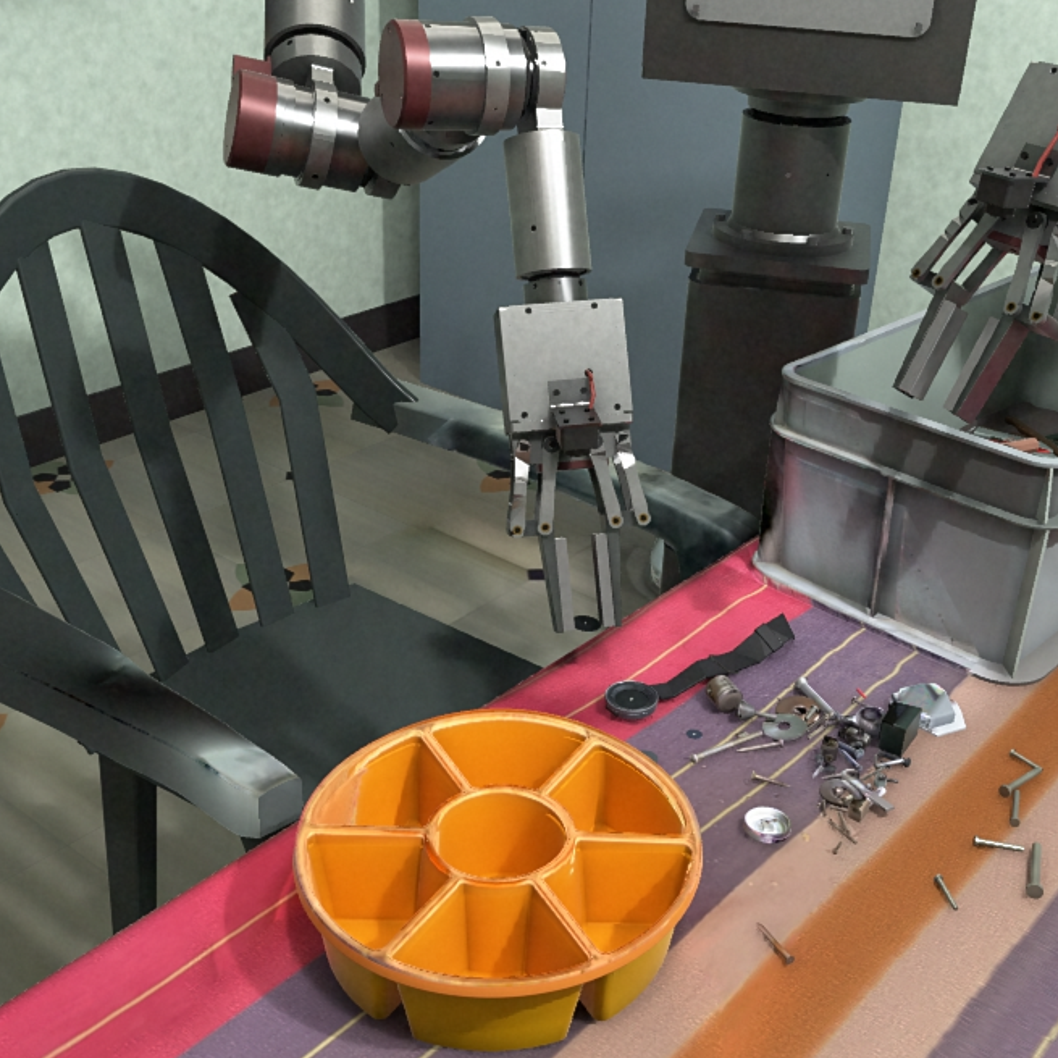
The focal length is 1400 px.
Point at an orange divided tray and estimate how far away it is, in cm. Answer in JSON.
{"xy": [496, 822], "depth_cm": 75.9}
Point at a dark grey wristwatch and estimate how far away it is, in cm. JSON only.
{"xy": [621, 698], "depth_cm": 92.0}
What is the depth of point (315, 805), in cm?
73.2
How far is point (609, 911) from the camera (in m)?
0.738
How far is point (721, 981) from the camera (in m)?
0.713
